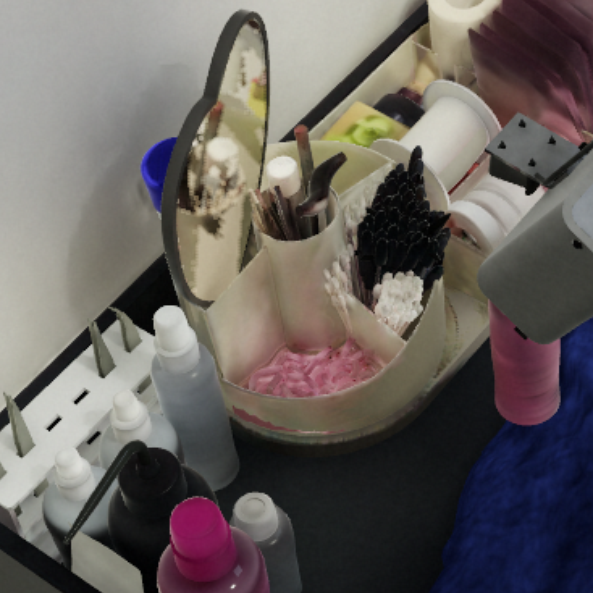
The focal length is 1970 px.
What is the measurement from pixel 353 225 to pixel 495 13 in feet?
0.58

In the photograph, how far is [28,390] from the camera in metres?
1.10

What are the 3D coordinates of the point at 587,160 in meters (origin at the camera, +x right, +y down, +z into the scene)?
(0.124, -0.058, 0.836)

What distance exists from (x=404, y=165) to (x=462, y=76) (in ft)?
0.39

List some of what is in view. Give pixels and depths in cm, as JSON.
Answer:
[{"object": "mirror", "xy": [199, 238], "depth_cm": 102.8}]

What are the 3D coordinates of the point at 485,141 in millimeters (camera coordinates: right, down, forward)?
(112, -92, 1167)

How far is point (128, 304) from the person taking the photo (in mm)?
1129

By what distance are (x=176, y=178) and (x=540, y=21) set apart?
308 mm

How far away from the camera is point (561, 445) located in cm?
107.6

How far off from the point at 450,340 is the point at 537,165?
29.5 cm

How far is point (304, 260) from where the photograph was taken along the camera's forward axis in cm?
107.3

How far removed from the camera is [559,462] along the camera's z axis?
42.07 inches

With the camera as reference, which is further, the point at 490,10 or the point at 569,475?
the point at 490,10

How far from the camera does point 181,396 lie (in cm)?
105.2

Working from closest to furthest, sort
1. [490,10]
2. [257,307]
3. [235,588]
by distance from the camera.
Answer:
[235,588], [257,307], [490,10]

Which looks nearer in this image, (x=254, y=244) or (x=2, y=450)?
(x=2, y=450)

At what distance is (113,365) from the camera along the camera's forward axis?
109.3 cm

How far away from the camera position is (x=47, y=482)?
109.3 cm
